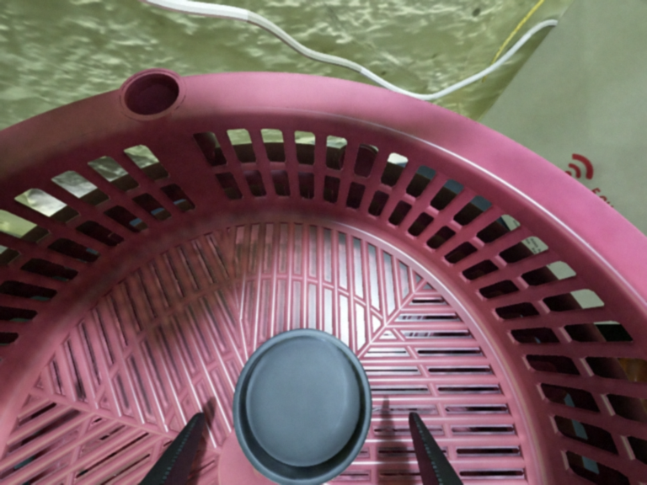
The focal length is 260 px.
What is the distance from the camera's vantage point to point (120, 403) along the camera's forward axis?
0.121 meters

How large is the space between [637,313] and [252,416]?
13.6 cm

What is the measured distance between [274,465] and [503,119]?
29.5cm

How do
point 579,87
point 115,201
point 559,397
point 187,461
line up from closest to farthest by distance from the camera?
point 187,461
point 115,201
point 559,397
point 579,87

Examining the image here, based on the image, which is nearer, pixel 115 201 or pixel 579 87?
pixel 115 201

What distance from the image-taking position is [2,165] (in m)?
0.087

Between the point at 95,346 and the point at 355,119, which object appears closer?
the point at 355,119

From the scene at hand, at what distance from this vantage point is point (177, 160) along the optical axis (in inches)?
4.34

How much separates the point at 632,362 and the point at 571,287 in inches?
9.18

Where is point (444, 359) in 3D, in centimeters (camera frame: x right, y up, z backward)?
(5.9, -5.7, -12.7)

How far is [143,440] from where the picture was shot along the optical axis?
0.117m

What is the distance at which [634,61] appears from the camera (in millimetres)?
145

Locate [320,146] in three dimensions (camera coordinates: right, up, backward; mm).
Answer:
(-1, 40, -107)

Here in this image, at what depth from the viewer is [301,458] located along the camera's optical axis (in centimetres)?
10.4

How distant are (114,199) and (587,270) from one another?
0.181m

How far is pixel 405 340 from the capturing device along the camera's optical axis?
0.129 m

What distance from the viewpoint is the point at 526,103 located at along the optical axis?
0.207m
